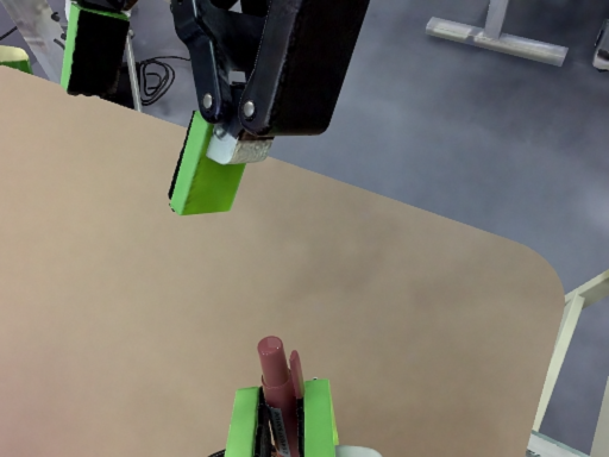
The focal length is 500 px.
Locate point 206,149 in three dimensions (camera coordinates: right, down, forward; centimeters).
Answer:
(-3.2, -2.6, 16.2)

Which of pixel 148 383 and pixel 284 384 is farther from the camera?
pixel 148 383

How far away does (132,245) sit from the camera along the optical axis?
0.373m

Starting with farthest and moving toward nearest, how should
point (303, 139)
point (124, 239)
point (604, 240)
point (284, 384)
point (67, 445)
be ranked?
point (303, 139) > point (604, 240) > point (124, 239) > point (67, 445) > point (284, 384)

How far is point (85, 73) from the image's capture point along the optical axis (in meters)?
0.216

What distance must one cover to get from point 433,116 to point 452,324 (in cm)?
146.8

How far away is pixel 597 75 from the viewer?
172.1 centimetres

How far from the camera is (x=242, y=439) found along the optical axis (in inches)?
5.01

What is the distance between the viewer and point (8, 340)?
13.25 inches

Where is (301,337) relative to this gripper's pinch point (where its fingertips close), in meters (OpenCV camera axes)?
(0.004, 0.014, 0.168)

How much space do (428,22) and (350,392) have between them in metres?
1.882

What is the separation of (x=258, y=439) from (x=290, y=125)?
0.084 meters

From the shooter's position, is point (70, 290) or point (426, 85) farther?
point (426, 85)

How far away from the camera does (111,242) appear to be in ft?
1.236

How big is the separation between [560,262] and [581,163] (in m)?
0.374

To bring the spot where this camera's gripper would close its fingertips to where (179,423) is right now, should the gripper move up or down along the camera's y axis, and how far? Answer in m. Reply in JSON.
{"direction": "down", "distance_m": 0.059}

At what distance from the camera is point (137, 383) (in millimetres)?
312

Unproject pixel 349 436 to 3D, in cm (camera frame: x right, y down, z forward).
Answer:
(2.5, 11.8, 28.4)

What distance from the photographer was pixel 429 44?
1.895 metres

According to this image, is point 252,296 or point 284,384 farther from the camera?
point 252,296

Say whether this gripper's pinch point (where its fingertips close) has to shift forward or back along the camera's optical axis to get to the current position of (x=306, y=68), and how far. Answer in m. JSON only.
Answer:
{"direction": "back", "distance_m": 0.019}

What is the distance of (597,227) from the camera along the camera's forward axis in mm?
1375

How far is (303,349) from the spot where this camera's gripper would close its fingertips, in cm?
16.5

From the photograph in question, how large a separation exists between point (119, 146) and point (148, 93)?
1.560 metres

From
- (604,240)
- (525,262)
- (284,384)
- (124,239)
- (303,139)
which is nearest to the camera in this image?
(284,384)

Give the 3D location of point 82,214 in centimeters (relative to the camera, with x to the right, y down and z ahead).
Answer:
(-17.6, -1.1, 39.5)

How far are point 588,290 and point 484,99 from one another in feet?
3.035
